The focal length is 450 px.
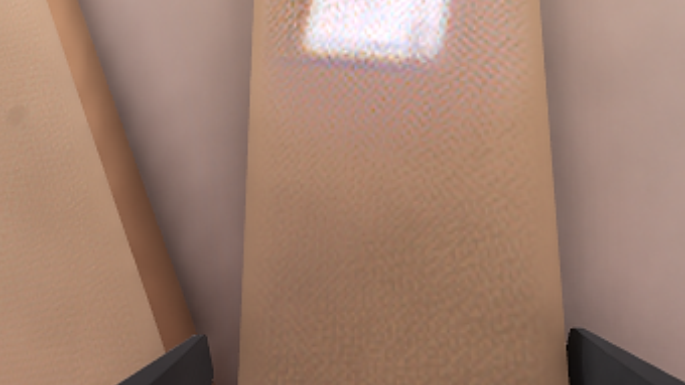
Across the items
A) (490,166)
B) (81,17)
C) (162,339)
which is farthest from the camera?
(81,17)

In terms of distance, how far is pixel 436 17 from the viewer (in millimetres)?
123

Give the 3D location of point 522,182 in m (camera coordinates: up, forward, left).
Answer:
(0.003, 0.109, -0.045)

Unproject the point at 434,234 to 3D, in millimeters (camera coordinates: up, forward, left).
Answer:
(-11, 112, -24)

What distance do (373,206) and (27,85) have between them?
14.7 centimetres

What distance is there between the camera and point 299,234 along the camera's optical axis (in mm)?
121

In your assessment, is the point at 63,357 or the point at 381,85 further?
the point at 63,357

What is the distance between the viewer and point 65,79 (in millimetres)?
173

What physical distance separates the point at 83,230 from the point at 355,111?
0.105 metres

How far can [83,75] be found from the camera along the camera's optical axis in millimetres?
179

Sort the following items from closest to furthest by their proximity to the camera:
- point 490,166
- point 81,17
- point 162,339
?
1. point 490,166
2. point 162,339
3. point 81,17

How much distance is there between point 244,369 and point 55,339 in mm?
81

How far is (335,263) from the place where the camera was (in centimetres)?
11.7

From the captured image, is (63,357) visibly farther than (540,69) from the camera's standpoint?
Yes

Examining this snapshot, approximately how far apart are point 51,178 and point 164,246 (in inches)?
1.81

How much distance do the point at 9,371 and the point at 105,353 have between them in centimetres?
4.0

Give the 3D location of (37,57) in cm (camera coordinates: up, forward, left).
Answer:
(5.1, 17.9, 11.4)

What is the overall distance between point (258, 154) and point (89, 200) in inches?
2.88

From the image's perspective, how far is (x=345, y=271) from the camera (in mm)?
116

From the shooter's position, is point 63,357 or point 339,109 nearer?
point 339,109

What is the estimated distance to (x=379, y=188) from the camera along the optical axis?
0.118 meters

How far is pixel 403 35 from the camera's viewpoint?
12.4 cm

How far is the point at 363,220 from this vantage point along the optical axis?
4.62 inches
